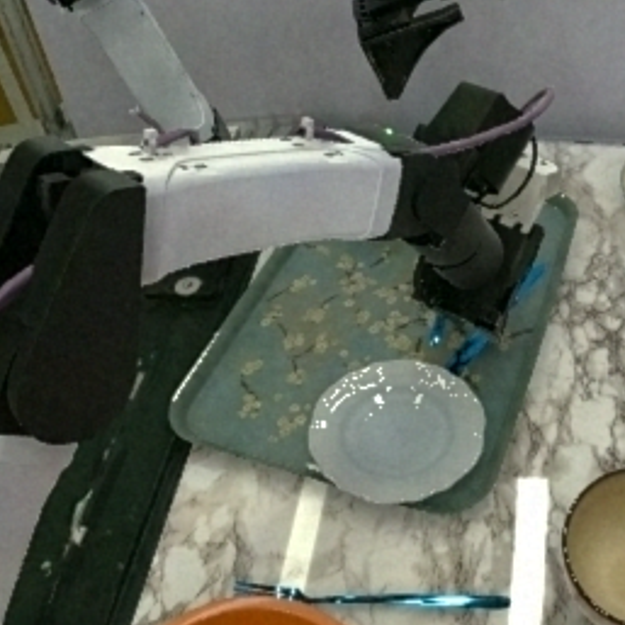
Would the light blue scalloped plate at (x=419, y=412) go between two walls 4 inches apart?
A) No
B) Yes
A
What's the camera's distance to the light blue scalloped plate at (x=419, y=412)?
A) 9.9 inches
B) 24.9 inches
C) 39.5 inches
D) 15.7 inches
B
